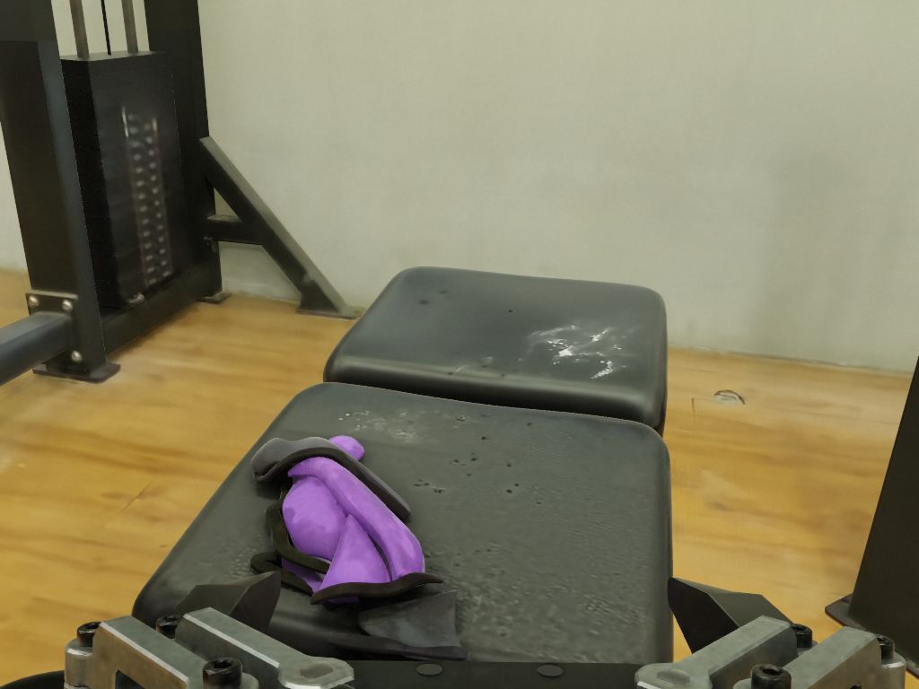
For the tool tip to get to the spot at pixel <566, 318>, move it 8.2 centimetres to the right, 7.3 centimetres up and 38.6 centimetres forward.
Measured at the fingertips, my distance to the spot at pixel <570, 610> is 13.3 centimetres.
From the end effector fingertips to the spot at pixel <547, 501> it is 18.8 centimetres.
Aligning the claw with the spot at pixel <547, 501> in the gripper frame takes 4.3 centimetres to the right and 2.1 centimetres down.
